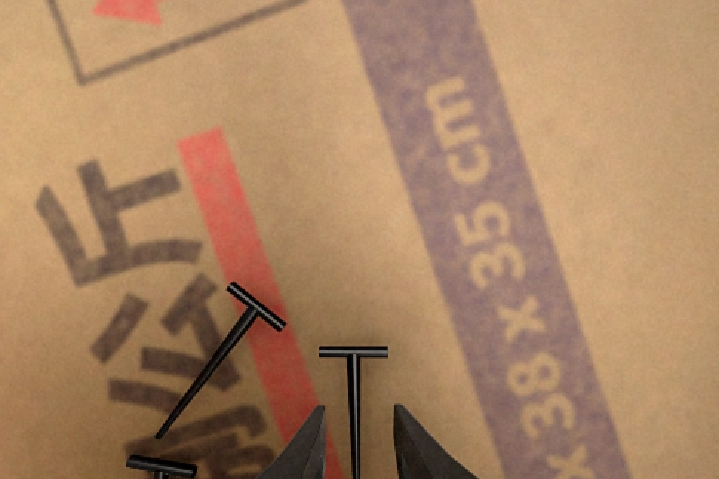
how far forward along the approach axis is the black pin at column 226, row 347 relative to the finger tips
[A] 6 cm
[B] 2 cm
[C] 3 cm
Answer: [B] 2 cm
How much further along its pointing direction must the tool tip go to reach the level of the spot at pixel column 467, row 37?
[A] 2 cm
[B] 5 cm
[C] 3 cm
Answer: [B] 5 cm
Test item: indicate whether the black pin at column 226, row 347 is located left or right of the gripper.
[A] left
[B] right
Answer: [A] left
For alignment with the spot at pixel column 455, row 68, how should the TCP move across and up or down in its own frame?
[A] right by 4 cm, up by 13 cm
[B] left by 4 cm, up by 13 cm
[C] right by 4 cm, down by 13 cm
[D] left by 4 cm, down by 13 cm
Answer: [A] right by 4 cm, up by 13 cm
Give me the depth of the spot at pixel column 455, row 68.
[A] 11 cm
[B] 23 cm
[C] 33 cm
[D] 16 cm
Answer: [A] 11 cm
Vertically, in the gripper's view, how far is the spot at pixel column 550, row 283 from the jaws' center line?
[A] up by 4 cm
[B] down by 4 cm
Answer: [A] up by 4 cm
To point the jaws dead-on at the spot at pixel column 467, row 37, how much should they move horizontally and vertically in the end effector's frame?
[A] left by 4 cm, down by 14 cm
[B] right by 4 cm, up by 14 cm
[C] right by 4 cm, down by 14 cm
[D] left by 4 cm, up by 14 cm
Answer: [B] right by 4 cm, up by 14 cm
